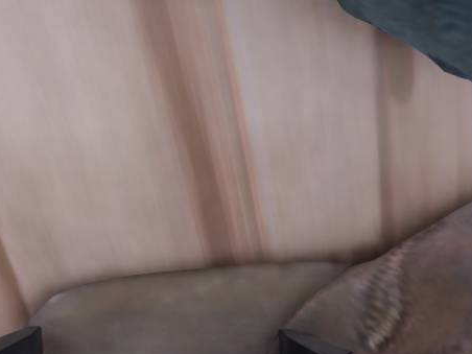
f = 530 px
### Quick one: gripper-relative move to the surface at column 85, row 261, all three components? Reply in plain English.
To get to the surface at column 85, row 261: 2.8 cm to the left, 1.9 cm up and 2.3 cm forward.

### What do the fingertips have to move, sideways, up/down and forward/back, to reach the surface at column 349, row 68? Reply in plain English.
6.0 cm to the right, 8.8 cm up and 1.5 cm forward, relative to the hand.

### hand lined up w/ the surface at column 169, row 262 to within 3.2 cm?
Yes.

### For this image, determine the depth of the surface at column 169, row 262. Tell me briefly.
19.6 cm from the camera.

